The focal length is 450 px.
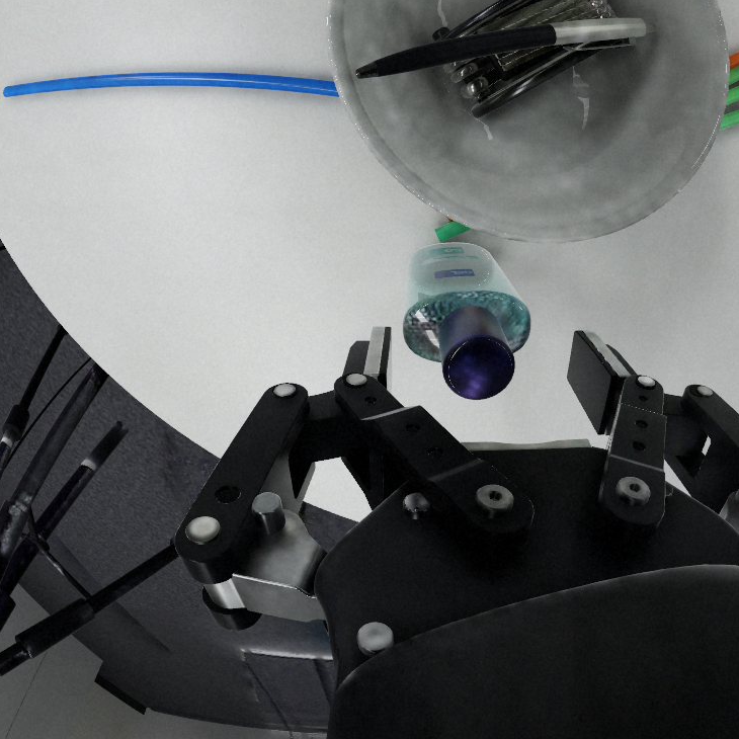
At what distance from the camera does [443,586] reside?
2.61 inches

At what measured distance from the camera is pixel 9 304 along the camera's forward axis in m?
1.127

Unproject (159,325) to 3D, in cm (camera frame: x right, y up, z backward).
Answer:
(-13.6, 2.6, -27.1)

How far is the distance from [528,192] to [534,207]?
0.015 meters

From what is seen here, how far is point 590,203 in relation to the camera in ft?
0.517

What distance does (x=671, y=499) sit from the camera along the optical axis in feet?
0.246

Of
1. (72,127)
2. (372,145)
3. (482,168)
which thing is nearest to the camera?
(372,145)

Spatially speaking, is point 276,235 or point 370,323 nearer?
point 276,235

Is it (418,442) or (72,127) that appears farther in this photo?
(72,127)

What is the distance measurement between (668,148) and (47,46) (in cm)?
35.3

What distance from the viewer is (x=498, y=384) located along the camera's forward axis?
139 millimetres

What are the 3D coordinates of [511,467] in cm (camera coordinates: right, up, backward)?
(2.9, -2.1, -9.0)

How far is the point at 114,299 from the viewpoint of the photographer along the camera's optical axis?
26.4 centimetres

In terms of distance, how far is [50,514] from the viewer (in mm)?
421

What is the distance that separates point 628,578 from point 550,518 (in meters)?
0.039

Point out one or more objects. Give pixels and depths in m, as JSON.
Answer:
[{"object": "clear teal sanitizer bottle", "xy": [439, 268], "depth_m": 0.188}, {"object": "green stick", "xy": [735, 94], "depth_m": 0.159}, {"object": "pen", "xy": [549, 31], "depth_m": 0.122}, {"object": "blue stick", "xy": [134, 78], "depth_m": 0.189}]

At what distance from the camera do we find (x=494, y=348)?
133mm

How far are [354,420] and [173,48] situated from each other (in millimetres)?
228
